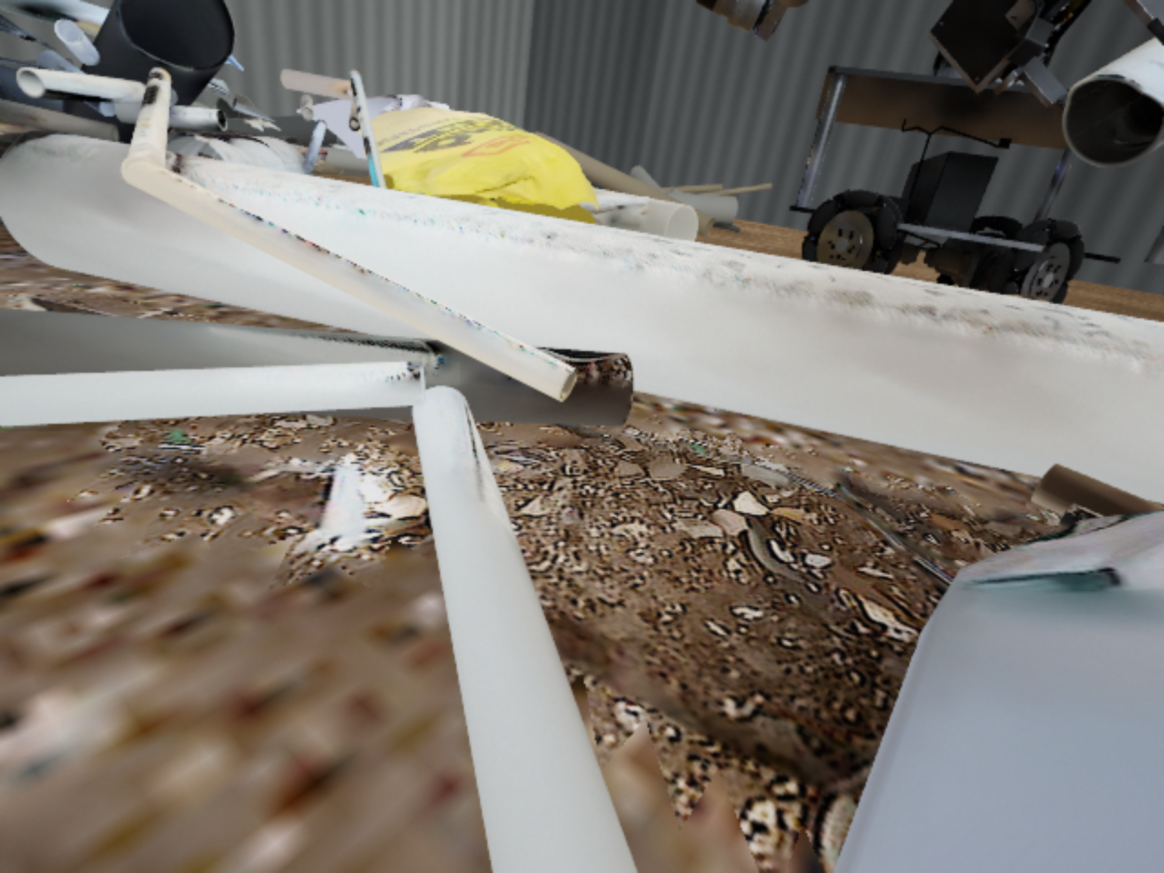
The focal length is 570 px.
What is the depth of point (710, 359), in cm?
37.8
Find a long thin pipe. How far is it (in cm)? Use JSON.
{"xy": [226, 215], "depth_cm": 35.4}
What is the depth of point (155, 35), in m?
0.783
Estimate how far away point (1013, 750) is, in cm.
11.8
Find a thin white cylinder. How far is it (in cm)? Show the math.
Pixel: (246, 391)
Edges: (211, 369), (213, 416)
Span in the image = √((213 - 211)² + (416 - 369)²) = 47 px
True span ≈ 2.3 cm
Depth = focal length · true span / span in the image = 570 · 2.3 / 47 = 27.9 cm
